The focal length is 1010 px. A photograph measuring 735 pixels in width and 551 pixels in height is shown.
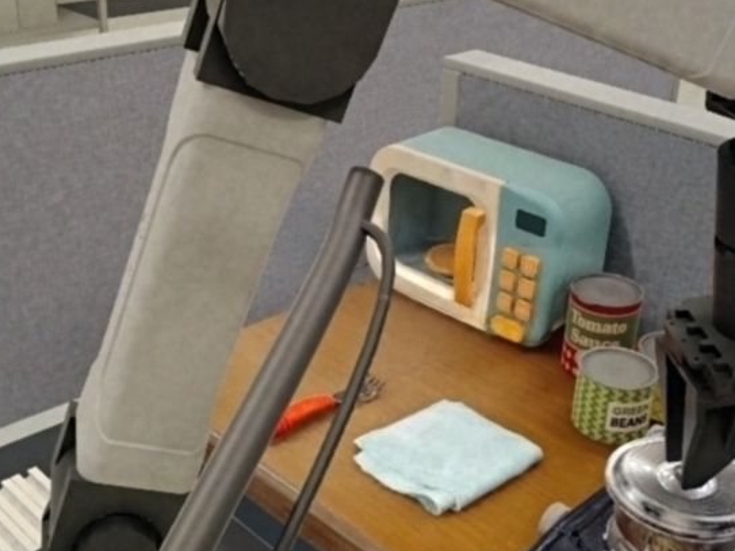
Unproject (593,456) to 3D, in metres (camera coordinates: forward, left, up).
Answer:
(0.785, -0.177, -0.142)

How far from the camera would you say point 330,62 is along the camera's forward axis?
0.395 metres

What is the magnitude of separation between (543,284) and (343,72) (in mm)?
518

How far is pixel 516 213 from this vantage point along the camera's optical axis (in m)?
0.877

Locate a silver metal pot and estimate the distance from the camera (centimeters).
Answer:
(650, 544), 57.8 centimeters

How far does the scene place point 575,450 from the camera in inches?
31.20

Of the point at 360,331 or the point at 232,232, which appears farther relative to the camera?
the point at 360,331

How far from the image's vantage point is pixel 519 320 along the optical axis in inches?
35.97

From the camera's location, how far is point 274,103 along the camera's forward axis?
409mm

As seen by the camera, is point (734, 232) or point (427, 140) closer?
point (734, 232)

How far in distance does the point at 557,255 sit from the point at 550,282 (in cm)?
2.6

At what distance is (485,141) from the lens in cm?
97.9

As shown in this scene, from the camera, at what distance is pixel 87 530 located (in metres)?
0.480

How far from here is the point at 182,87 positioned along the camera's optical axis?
43.9 centimetres

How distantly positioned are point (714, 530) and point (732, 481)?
4.9 centimetres

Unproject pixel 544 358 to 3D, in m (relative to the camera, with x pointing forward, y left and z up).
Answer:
(0.916, -0.161, -0.075)

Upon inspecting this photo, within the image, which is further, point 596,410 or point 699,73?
point 596,410

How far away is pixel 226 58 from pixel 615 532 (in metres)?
0.398

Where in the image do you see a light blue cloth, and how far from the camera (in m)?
[441,470], 0.748 m
